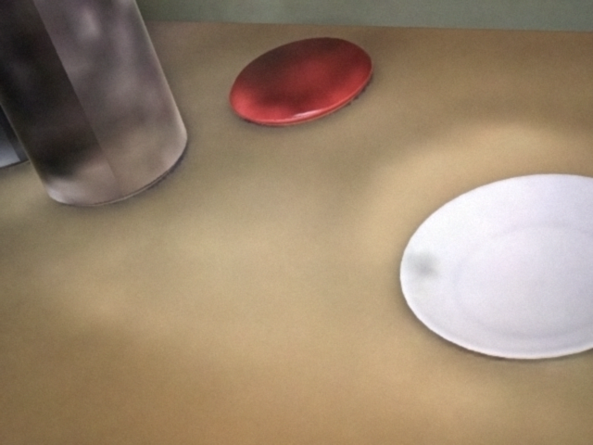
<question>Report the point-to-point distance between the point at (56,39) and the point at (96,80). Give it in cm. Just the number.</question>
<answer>2.6</answer>
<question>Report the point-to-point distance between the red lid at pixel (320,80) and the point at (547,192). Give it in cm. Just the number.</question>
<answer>15.3</answer>
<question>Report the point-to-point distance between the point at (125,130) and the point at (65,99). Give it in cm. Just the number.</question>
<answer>3.1</answer>
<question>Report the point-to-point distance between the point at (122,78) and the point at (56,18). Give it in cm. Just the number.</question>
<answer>4.2</answer>
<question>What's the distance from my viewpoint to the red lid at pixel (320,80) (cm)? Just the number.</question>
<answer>47.5</answer>
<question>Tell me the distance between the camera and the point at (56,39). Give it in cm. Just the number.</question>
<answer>39.9</answer>
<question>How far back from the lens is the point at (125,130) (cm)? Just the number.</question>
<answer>43.2</answer>
